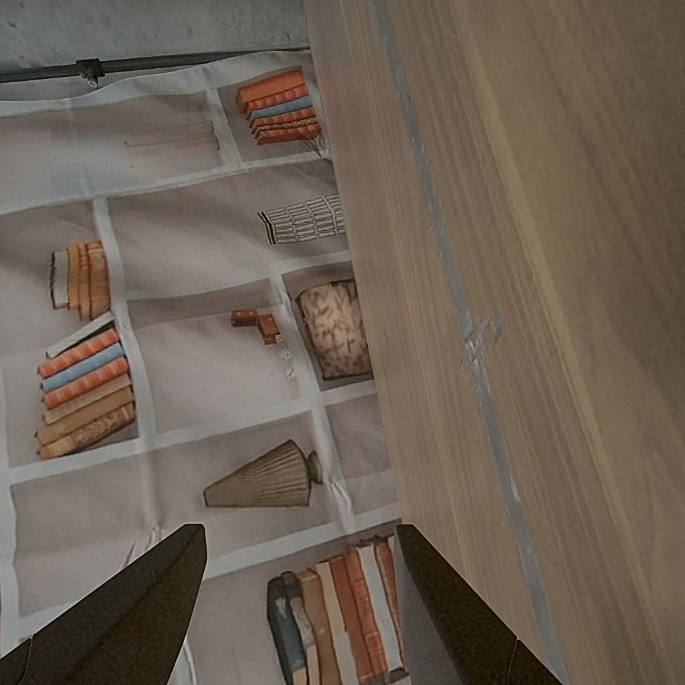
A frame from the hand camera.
> What distance separates the spot at (533, 375) from the camera, in cm?
~19.4cm.
> What is the distance between the camera and the spot at (428, 307), in cm?
~30.8cm.
> Does the camera see the spot at (207, 38) from a shorter distance than the spot at (220, 616)? Reply YES or NO.
NO.
> Depth of the spot at (281, 106) from the viewer, in cm?
~64.6cm.
> Measure how far the spot at (281, 106) and the spot at (136, 225) are from each other. (Unit: cm)
~30.5cm.
